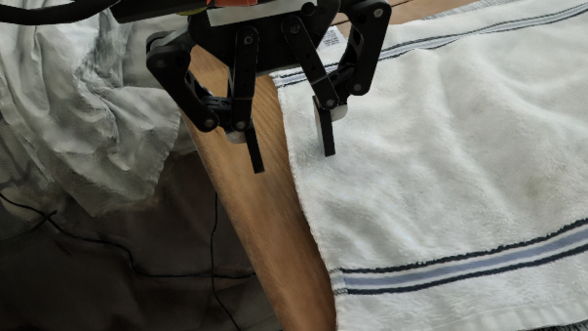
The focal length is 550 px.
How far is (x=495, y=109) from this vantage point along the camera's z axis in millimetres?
366

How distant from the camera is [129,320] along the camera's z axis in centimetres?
100.9

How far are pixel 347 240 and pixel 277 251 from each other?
4.3 centimetres

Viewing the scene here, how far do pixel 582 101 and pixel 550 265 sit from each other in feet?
0.491

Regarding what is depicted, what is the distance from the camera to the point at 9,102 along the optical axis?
0.695 metres

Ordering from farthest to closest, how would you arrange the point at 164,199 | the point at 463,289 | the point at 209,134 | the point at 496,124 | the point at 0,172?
the point at 164,199, the point at 0,172, the point at 209,134, the point at 496,124, the point at 463,289

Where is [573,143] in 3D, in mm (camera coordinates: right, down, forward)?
(173, -14, 341)

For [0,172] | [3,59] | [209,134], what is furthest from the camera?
[0,172]

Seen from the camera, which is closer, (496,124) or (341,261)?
(341,261)

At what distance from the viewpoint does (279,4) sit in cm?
29.0

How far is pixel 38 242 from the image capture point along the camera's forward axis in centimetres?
85.3

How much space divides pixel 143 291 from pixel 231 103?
737mm

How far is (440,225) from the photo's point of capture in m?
0.317

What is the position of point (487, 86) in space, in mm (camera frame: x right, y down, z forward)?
(135, -55, 387)

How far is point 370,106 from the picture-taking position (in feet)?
1.341

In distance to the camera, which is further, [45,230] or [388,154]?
[45,230]

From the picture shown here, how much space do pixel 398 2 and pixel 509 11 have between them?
0.109 m

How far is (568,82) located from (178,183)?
0.685 metres

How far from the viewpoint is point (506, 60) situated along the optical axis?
1.436 ft

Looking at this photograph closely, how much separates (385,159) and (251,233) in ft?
0.335

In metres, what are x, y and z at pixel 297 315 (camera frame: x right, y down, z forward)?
(0.002, 0.079, 0.291)

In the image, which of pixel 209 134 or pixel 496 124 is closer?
pixel 496 124

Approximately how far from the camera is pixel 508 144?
13.74 inches
